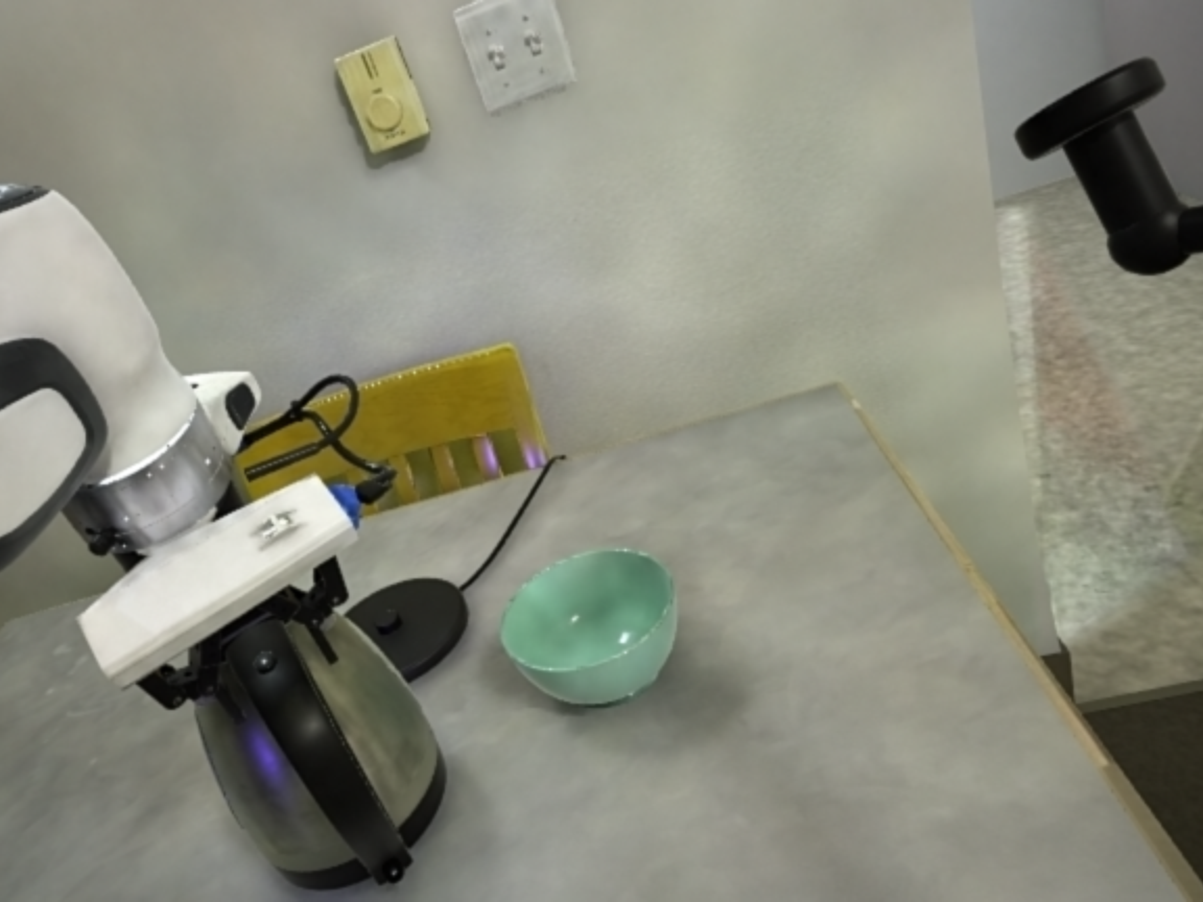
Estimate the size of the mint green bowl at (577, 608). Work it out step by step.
Physical size ≈ 14.8 cm
Opposite edges: (499, 628), (676, 628)
Size in the image = 676 - 499 = 177 px
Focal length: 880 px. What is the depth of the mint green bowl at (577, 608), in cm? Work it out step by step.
Depth = focal length · physical size / size in the image = 880 · 14.8 / 177 = 73.6 cm
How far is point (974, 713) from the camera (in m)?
0.592
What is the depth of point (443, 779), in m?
0.698
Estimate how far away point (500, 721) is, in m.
0.746
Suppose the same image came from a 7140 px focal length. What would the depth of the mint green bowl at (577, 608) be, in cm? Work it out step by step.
Depth = focal length · physical size / size in the image = 7140 · 14.8 / 177 = 597.0 cm
